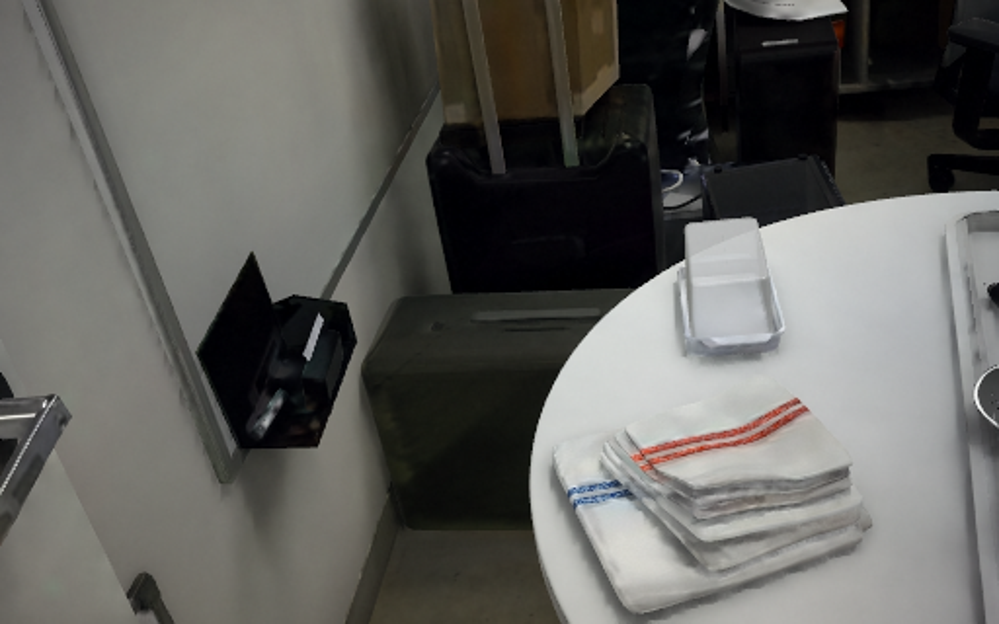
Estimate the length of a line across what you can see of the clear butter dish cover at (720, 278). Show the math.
Real size ≈ 8.0 cm
Edge pixels: (685, 281), (768, 274)
Size in pixels = √((768 − 685)² + (281 − 274)²) = 83 px
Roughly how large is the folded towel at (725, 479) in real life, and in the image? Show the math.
Real size ≈ 15.6 cm
Edge pixels: (651, 508), (834, 438)
Size in pixels = √((834 − 651)² + (508 − 438)²) = 196 px
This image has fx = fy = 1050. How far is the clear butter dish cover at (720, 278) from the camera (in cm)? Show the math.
Depth = focal length × real size ÷ size in pixels = 1050 × 8.0 ÷ 83 = 101.2 cm
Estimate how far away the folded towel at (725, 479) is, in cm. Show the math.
Depth = focal length × real size ÷ size in pixels = 1050 × 15.6 ÷ 196 = 83.6 cm
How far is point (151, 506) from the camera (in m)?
1.129
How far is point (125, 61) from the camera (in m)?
1.102
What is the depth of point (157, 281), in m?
1.133
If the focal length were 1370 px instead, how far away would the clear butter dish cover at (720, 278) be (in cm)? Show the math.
Depth = focal length × real size ÷ size in pixels = 1370 × 8.0 ÷ 83 = 132.0 cm
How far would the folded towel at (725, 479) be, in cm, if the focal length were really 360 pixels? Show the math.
Depth = focal length × real size ÷ size in pixels = 360 × 15.6 ÷ 196 = 28.7 cm
